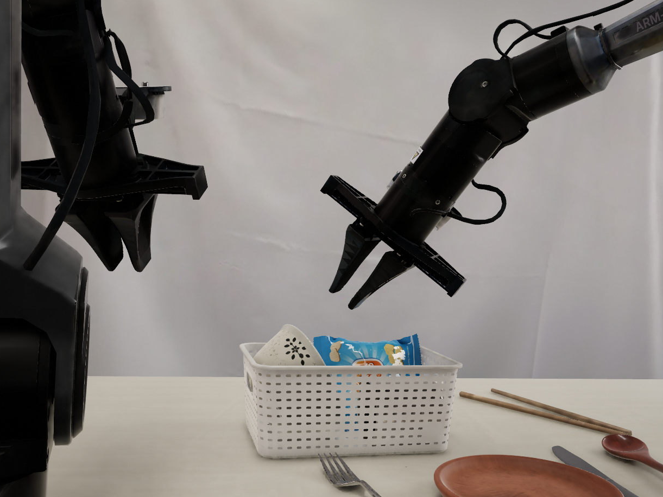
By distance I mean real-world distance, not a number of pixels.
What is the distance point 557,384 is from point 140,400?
637 mm

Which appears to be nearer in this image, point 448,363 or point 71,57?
point 71,57

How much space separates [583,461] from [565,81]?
14.53 inches

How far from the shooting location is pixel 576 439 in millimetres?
759

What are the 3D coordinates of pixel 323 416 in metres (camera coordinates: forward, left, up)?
(0.653, 0.007, -0.163)

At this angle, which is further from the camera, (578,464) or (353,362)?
(353,362)

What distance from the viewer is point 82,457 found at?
0.629 metres

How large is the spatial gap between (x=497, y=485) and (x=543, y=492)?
0.121 ft

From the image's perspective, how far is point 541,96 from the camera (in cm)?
56.1

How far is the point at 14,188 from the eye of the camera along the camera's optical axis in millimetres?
249

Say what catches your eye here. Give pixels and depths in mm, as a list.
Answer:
- brown wooden chopstick (582, 424): 809 mm
- white basket (272, 448): 644 mm
- silver metal fork (368, 488): 544 mm
- brown wooden spoon (632, 446): 708 mm

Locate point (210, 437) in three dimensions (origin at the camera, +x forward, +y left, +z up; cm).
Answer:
(70.7, 12.6, -19.9)

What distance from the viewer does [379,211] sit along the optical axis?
2.077 feet

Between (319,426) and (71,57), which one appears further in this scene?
(319,426)

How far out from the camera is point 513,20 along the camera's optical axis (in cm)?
59.9

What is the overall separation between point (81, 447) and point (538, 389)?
66.8 cm

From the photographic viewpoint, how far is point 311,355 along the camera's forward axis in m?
0.673

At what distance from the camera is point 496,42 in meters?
0.611
